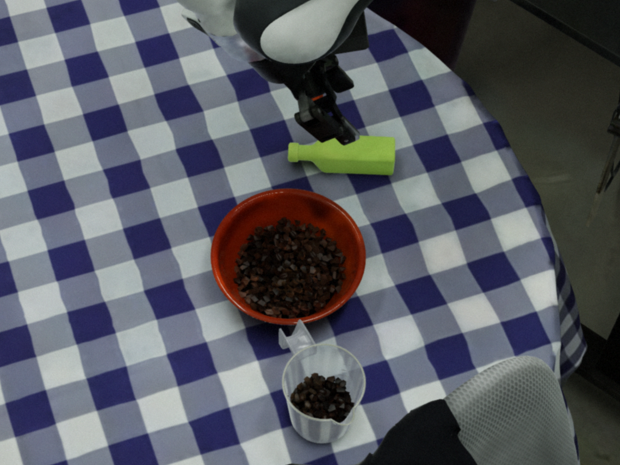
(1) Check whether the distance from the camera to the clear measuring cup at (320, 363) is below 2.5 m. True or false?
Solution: true
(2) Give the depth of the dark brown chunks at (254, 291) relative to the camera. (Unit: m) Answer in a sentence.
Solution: It's about 1.6 m away.
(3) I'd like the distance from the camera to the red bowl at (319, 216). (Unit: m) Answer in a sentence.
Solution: Its depth is about 1.6 m.
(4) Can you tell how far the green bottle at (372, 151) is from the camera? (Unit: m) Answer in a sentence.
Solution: The green bottle at (372, 151) sits about 1.7 m away.
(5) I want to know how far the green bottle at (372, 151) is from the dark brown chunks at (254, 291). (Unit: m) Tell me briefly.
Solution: 0.2 m or so.
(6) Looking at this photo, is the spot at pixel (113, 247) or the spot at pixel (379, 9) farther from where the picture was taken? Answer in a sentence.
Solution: The farther one is the spot at pixel (379, 9).
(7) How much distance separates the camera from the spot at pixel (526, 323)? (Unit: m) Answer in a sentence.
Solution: I'd estimate 1.6 m.
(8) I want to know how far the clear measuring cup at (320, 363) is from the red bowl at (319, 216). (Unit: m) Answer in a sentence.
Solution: They're about 0.2 m apart.
